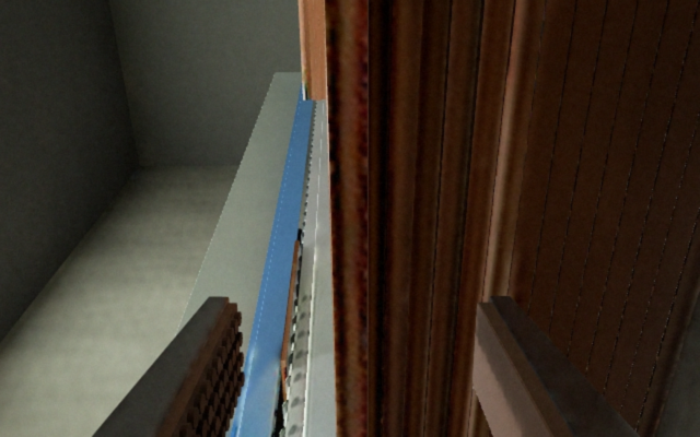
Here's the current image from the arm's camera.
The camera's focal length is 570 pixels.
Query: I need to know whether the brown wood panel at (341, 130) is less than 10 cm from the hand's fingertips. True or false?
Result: True.
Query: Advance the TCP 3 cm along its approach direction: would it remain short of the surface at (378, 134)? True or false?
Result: True.
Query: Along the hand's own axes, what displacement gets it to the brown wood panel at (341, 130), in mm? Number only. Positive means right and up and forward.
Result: [-4, 46, 6]
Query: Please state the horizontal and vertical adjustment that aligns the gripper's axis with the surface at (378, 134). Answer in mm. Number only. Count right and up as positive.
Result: [7, 38]
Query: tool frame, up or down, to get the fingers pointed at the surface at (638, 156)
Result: up
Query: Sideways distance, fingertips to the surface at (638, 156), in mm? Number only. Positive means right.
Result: 93
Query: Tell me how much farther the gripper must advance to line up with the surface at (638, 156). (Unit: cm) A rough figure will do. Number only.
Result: 7
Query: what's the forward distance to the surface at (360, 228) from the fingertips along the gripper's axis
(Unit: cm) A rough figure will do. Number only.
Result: 1
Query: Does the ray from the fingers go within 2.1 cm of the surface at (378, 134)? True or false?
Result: False.
